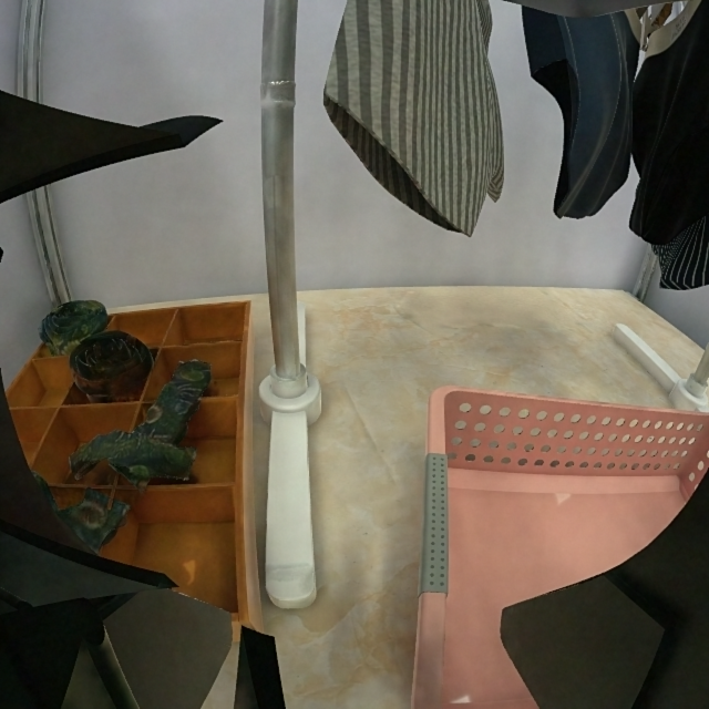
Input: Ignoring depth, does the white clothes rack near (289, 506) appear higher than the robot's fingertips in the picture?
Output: yes
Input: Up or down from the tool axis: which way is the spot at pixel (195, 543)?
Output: down
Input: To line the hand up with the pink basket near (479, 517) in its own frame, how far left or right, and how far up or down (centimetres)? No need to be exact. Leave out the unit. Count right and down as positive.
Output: [9, 4]
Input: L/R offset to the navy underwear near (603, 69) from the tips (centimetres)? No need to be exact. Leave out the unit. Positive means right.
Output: 13
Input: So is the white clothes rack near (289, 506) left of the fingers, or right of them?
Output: left
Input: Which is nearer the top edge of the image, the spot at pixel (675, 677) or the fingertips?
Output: the fingertips
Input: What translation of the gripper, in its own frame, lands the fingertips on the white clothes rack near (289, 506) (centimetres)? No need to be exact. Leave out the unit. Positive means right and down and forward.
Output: [-5, 2, 14]
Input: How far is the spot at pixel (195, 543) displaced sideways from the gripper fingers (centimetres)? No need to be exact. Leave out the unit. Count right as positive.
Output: -11
